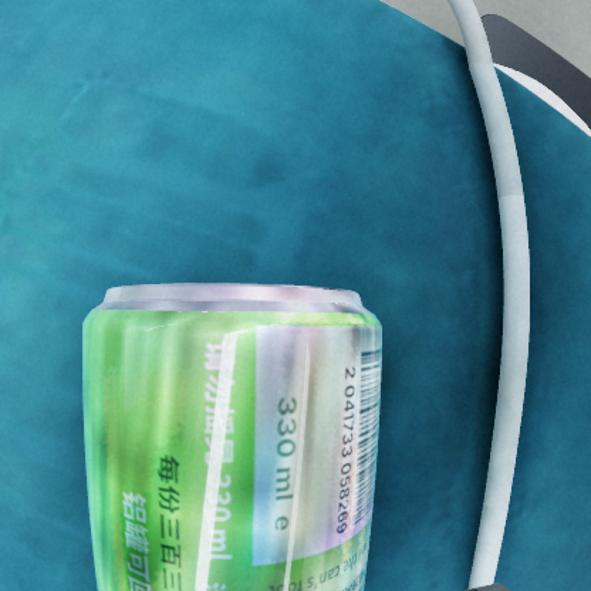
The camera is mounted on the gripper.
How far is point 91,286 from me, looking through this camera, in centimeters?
Somewhere near 11.4 centimeters.
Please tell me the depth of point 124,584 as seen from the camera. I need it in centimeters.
It's 6.1 centimeters away.
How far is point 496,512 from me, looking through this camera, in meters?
Roughly 0.112 meters from the viewpoint.
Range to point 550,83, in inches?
Depth: 28.6 inches.
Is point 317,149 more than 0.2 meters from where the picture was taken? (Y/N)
N.
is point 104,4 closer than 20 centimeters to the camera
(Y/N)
Y.
